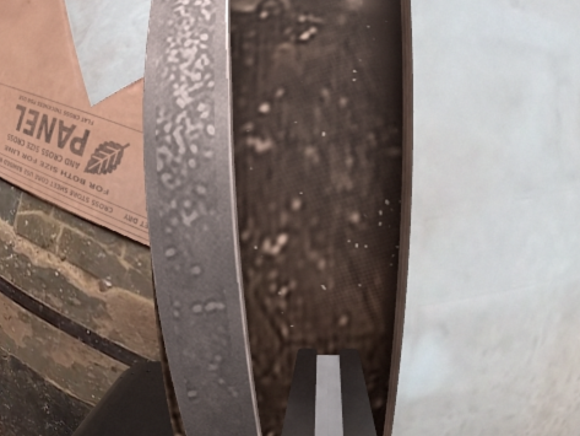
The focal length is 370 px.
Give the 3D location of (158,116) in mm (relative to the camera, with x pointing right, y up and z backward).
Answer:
(-39, 30, -101)

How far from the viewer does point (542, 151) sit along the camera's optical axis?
88 millimetres

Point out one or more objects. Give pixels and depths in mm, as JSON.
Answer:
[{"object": "grey steel flat file", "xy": [222, 385], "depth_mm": 111}]

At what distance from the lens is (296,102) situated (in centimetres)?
10.5

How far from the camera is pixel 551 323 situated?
0.310ft

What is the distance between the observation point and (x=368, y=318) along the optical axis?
11.2 centimetres

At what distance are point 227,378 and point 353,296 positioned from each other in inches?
1.92

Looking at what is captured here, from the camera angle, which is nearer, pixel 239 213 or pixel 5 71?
pixel 239 213

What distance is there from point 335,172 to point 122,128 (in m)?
0.574

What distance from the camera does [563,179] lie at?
0.089 metres

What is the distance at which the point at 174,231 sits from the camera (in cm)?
10.5

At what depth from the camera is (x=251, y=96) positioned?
0.346 feet

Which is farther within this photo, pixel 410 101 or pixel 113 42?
pixel 113 42

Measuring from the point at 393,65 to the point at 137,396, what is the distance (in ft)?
1.498

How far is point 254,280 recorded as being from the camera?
0.112 m

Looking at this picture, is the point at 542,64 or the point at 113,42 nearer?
the point at 542,64

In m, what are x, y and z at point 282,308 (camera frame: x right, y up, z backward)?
(-0.002, -0.028, -0.113)

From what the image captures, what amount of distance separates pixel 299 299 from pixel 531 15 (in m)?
0.115
